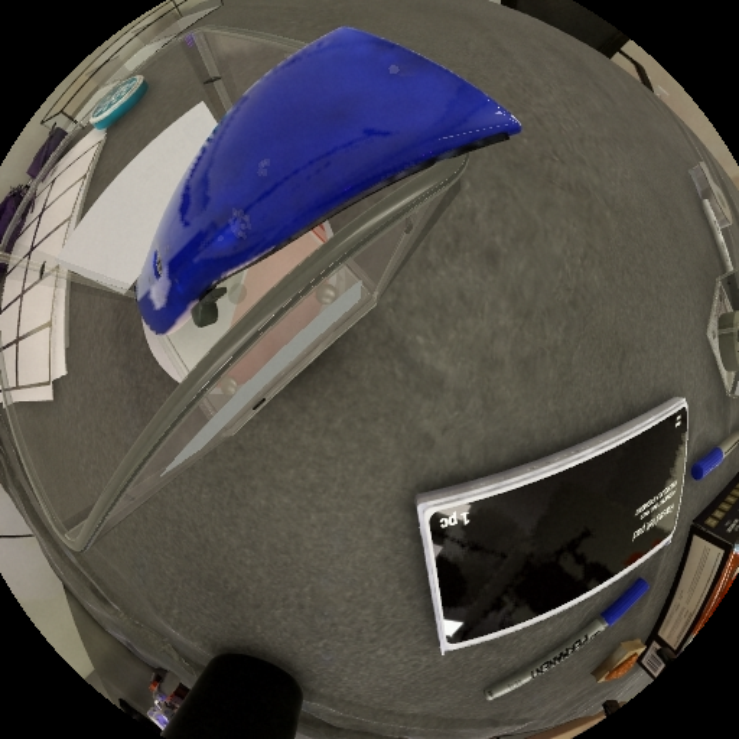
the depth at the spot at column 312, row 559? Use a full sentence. Relative to the camera, the spot at column 312, row 559 sits at a depth of 5.1 inches.
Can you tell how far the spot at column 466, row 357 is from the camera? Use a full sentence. The camera sees the spot at column 466, row 357 at a depth of 5.1 inches.
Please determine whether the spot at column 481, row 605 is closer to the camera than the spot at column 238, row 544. Yes.
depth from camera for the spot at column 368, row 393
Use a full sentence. The scene depth at the spot at column 368, row 393 is 5.1 inches.
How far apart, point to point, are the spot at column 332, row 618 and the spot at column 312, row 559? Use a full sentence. Measured in 3D, the distance from the spot at column 332, row 618 to the spot at column 312, row 559 is 2.0 inches.
